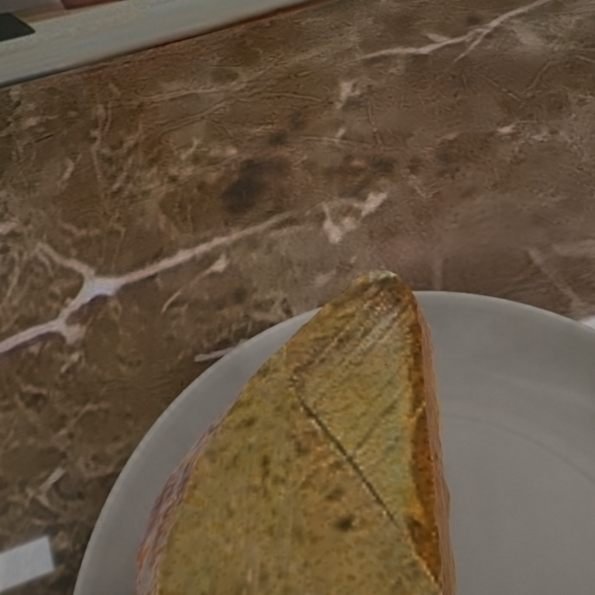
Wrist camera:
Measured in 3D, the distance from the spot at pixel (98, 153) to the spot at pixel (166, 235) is seventy-five millimetres.
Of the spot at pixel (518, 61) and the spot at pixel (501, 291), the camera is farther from the spot at pixel (518, 61).
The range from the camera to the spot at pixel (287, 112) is three hundred ninety-three millimetres.
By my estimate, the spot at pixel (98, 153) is three hundred seventy-two millimetres from the camera.
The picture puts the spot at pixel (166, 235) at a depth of three hundred thirty-eight millimetres.
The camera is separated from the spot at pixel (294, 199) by three hundred fifty-three millimetres.
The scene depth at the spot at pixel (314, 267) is three hundred twenty-seven millimetres.
